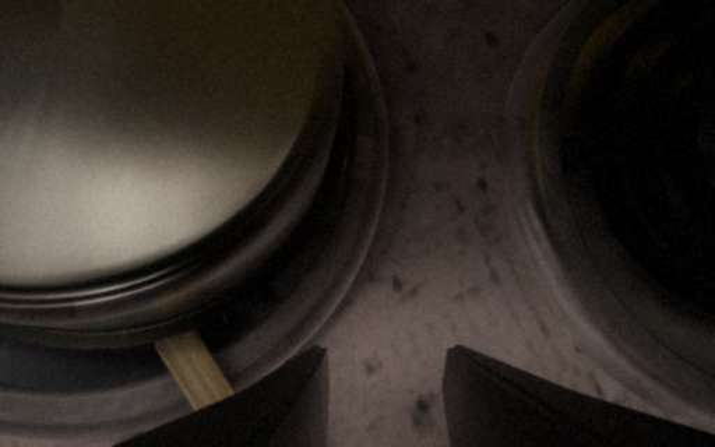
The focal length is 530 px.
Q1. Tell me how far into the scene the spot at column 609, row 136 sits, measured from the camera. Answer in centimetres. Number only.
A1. 12.7

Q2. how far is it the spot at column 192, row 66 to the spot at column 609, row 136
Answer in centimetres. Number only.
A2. 9.8

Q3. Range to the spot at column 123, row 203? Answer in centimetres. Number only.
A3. 7.7

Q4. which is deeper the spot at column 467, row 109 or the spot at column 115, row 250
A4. spot at column 467, row 109

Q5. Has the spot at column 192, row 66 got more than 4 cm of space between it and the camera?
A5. yep

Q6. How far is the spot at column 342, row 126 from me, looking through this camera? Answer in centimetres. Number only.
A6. 11.5

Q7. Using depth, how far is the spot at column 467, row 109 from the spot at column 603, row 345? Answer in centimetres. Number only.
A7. 6.9

